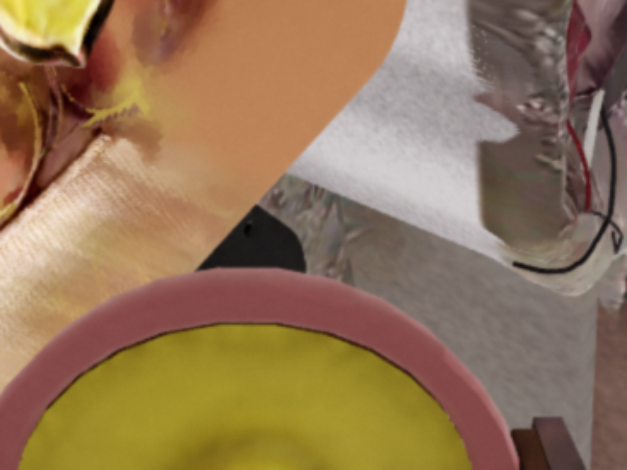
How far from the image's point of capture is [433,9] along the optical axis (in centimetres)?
78.9

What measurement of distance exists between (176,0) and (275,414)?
0.400 meters

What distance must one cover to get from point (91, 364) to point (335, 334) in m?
0.028

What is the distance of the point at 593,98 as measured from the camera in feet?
3.073

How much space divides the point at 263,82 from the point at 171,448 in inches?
15.67

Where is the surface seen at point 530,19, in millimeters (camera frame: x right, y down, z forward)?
(134, -133, 728)

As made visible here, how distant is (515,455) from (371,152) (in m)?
0.797

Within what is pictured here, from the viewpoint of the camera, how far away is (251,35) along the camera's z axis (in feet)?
1.786

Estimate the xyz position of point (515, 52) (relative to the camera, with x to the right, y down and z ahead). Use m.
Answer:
(0.130, -0.118, 0.757)

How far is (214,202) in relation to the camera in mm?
487

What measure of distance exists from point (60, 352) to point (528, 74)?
0.664 meters

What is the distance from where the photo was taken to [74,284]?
1.510 ft

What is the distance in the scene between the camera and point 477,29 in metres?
0.769

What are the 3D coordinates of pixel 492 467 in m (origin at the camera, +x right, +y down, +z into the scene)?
(0.022, 0.028, 0.141)

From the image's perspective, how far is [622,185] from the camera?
0.973m

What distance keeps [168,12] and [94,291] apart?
0.439ft

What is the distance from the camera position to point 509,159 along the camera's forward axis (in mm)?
831

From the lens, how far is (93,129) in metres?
0.498
